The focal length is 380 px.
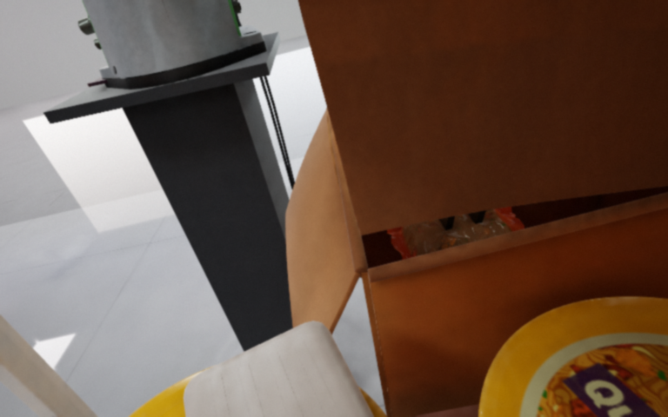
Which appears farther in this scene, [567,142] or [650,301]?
[650,301]

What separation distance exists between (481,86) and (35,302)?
5.391 feet

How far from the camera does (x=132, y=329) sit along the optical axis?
110.0 centimetres

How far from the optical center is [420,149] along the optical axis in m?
0.155

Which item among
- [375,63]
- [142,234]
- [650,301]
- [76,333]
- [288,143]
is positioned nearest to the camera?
[375,63]

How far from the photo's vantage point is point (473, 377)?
0.245 metres

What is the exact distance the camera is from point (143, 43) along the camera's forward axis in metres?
0.363

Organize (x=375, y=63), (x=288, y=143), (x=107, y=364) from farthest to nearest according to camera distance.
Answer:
(x=288, y=143) > (x=107, y=364) > (x=375, y=63)

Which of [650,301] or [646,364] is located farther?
[650,301]

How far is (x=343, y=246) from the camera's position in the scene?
0.750 ft

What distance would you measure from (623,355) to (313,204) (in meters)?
0.212

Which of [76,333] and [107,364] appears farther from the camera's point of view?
[76,333]

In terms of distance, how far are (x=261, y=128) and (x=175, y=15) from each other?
0.645 feet

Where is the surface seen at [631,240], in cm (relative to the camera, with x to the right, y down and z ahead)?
(15.3, 1.6, 19.7)

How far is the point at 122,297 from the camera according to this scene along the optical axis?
123.9 centimetres

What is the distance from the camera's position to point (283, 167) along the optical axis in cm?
183.9

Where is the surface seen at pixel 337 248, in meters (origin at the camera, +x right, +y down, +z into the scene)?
(0.002, 0.025, 0.238)

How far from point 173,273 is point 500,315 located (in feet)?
4.135

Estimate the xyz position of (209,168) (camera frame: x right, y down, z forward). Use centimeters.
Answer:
(-15.6, -5.1, 47.8)

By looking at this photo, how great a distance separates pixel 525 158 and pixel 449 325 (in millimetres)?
106

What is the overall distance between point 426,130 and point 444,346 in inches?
5.46

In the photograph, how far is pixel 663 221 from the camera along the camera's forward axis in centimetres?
19.3

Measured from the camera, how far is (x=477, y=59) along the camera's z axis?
0.462 ft
